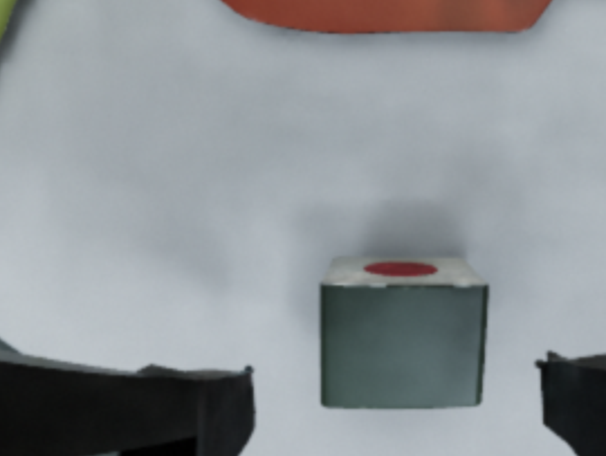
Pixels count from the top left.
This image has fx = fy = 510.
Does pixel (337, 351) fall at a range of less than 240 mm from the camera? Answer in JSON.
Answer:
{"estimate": true}
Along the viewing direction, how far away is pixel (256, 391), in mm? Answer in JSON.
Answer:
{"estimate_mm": 151}
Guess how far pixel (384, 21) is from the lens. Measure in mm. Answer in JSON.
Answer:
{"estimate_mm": 131}
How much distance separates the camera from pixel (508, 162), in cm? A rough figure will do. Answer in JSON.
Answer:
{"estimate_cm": 13}
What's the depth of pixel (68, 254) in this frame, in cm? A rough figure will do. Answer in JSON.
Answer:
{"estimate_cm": 16}
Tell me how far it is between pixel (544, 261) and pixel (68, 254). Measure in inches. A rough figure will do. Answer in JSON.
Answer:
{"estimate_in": 6}
